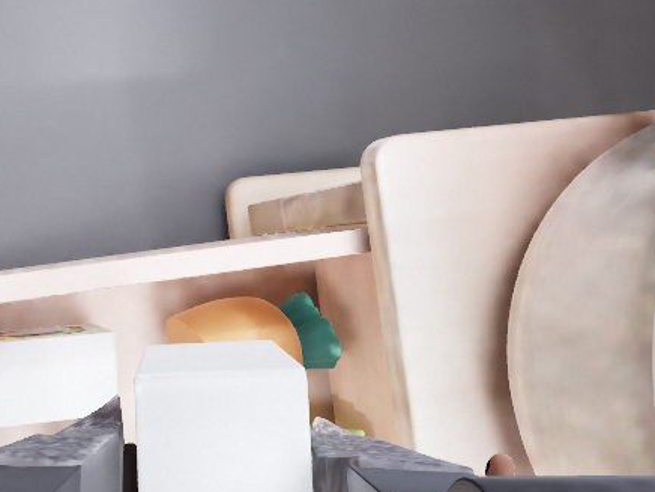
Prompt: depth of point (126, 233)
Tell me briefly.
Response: Around 27.3 cm.

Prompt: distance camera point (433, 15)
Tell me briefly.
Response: I'd estimate 32.3 cm.

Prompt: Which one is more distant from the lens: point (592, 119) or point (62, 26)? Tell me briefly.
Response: I think point (62, 26).

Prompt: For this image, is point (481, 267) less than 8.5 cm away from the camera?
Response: no

